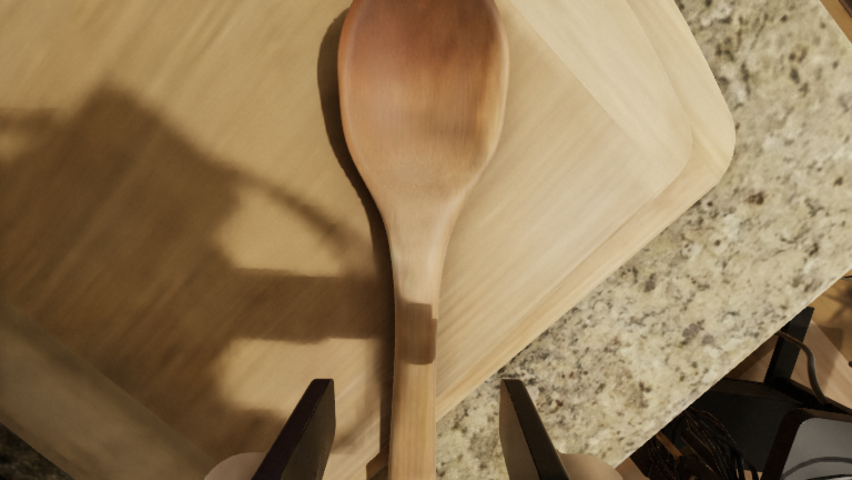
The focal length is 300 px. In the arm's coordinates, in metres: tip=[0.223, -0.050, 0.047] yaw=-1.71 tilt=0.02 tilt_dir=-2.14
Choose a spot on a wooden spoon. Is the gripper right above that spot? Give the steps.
Wooden spoon: pixel (452, 76)
Spot straight below the gripper: (418, 349)
Gap right in the image ≈ 0.015 m
Gap up in the image ≈ 0.118 m
Image right, in the arm's axes = (cos(yaw), sin(yaw)) = (cos(-1.71), sin(-1.71)) = (-0.139, -0.990)
Image up, in the arm's axes = (-sin(yaw), cos(yaw)) = (0.990, -0.139)
Move = gap right * image right + gap up * image up = 0.015 * (-0.139, -0.990) + 0.118 * (0.990, -0.139) = (0.115, -0.031) m
Target = tip + move = (0.223, -0.050) + (0.115, -0.031) = (0.338, -0.081) m
Length of the move = sqrt(0.115^2 + (-0.031)^2) = 0.119 m
Lined up (within 0.02 m)? 0.119 >= 0.02, so no
